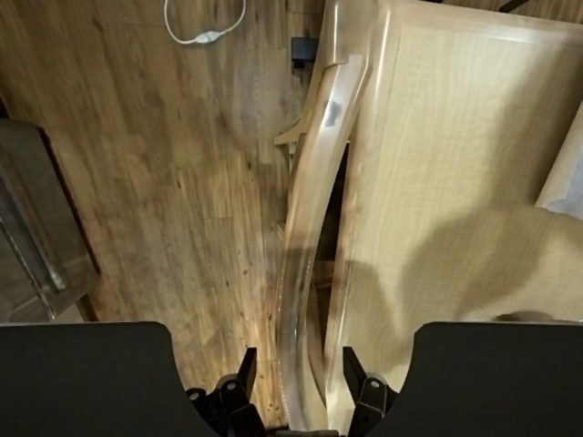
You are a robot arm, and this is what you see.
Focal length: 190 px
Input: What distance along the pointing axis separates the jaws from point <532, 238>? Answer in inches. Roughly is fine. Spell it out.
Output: Five inches
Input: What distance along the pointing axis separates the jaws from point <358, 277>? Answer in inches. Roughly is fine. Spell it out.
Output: Four inches
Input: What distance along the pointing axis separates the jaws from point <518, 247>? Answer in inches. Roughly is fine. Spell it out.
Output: Five inches
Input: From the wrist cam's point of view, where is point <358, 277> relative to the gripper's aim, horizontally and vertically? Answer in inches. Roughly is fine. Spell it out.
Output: Right four inches; up two inches
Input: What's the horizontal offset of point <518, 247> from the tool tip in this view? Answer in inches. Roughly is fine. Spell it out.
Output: Right thirteen inches
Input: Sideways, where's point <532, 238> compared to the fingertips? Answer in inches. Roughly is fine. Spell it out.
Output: Right fourteen inches
